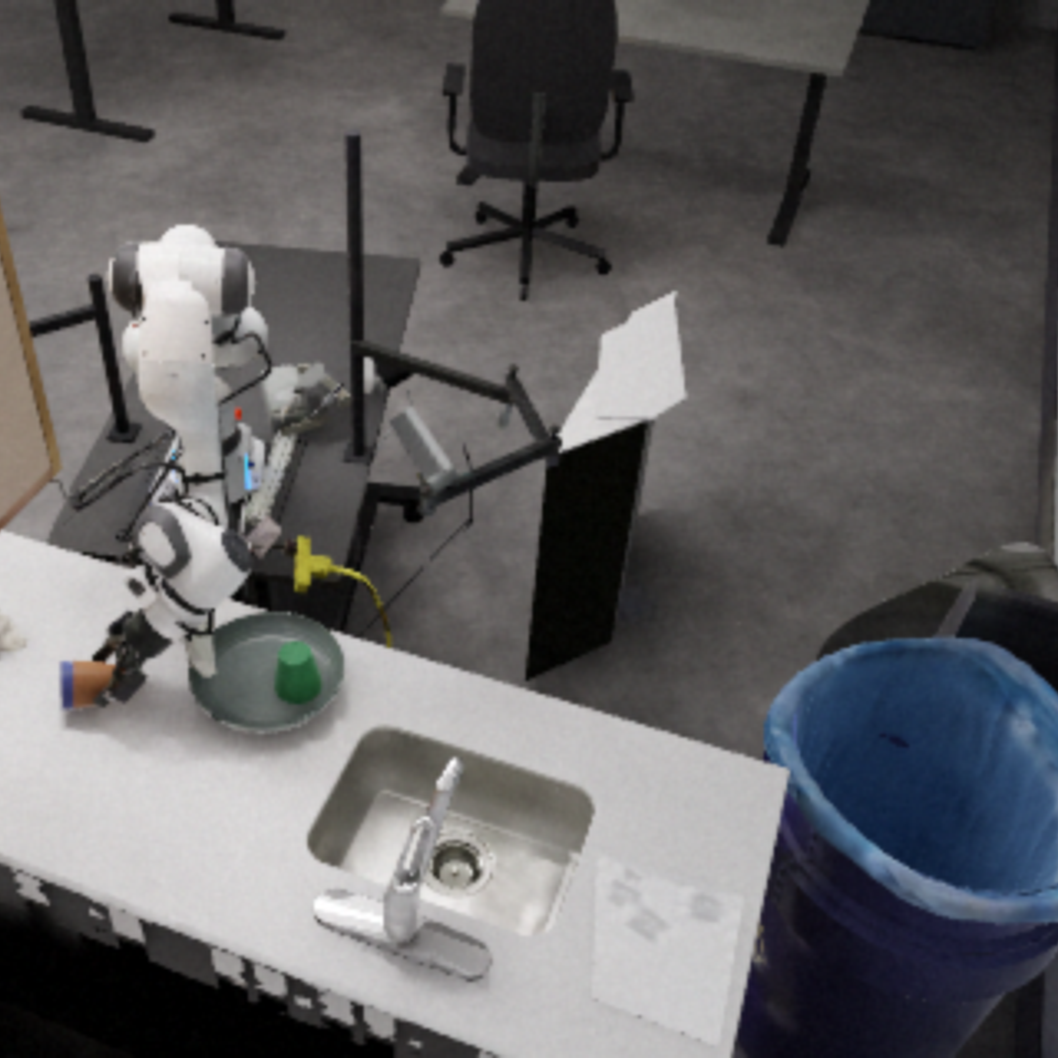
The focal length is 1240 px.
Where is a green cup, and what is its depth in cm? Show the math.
Pixel: (295, 659)
Endpoints: (297, 641), (297, 704)
Size in pixels = 704 - 641 = 63 px
Real size ≈ 10.0 cm
Distance from the camera = focal length × real size / size in pixels = 1240 × 10.0 / 63 = 196.8 cm
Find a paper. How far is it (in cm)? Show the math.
Pixel: (656, 924)
Endpoints: (595, 938), (733, 961)
Size in pixels = √((733 - 595)² + (961 - 938)²) = 140 px
Real size ≈ 18.5 cm
Distance from the camera = focal length × real size / size in pixels = 1240 × 18.5 / 140 = 163.9 cm
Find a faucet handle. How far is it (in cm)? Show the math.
Pixel: (401, 894)
Endpoints: (395, 925), (421, 817)
Size in pixels = √((421 - 395)² + (925 - 817)²) = 111 px
Real size ≈ 14.1 cm
Distance from the camera = focal length × real size / size in pixels = 1240 × 14.1 / 111 = 157.5 cm
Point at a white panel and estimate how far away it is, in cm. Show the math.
Pixel: (636, 355)
Endpoints: (598, 360), (681, 360)
Size in pixels = 681 - 598 = 83 px
Real size ≈ 19.6 cm
Distance from the camera = focal length × real size / size in pixels = 1240 × 19.6 / 83 = 292.8 cm
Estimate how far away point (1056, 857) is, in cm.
203.6
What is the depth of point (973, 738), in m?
2.209
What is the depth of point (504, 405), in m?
2.310
